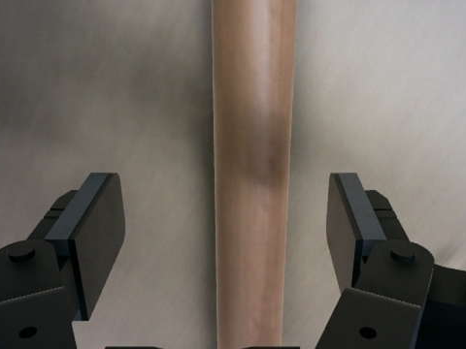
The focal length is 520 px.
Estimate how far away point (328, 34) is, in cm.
16.6
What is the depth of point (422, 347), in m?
0.102
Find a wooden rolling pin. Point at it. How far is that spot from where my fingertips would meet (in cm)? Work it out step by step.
Where the fingertips would meet: pixel (224, 206), depth ≈ 14.5 cm
Wooden rolling pin: pixel (238, 119), depth ≈ 15.3 cm
Ahead = object depth − fingertip depth = 15.3 − 14.5 = 0.8 cm
Right of the fingertips ≈ 0.4 cm
Down from the fingertips ≈ -2.5 cm
Distance = √(ahead² + right² + down²) = √(0.8² + 0.4² + (-2.5)²) = 2.7 cm
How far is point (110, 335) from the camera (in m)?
0.219
